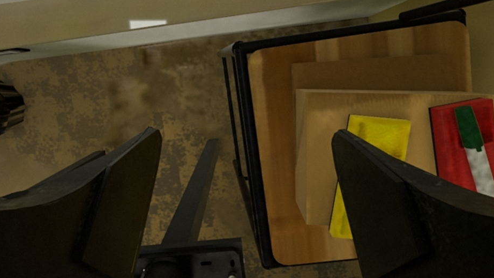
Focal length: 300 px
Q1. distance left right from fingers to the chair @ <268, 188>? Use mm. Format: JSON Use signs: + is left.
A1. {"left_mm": -52}

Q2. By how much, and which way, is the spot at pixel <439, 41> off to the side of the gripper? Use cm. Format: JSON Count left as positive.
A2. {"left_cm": -27.4}

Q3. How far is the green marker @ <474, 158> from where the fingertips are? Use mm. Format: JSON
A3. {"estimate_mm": 304}

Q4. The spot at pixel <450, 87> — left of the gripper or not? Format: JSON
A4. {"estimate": false}

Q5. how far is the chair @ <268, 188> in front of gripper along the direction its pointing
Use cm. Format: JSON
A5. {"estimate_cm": 9.1}

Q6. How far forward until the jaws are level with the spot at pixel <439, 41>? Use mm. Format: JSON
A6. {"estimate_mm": 243}

